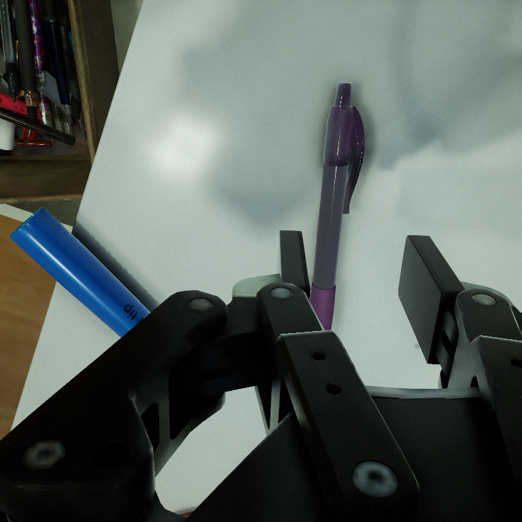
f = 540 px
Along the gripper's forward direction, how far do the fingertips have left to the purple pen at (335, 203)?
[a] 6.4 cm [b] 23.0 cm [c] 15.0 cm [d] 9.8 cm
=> [a]
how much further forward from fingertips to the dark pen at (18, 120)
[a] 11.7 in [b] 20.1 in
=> [a]
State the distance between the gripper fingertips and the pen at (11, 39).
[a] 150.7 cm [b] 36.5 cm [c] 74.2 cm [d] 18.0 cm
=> [b]
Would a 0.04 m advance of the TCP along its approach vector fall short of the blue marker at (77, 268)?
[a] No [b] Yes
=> [b]
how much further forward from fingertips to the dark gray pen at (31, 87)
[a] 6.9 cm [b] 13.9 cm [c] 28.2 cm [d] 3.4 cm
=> [c]
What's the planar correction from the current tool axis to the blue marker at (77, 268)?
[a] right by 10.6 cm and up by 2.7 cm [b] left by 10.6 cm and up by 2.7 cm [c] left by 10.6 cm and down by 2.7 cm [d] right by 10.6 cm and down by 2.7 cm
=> [c]
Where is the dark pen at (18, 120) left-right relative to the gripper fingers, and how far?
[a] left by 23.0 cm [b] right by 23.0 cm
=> [a]
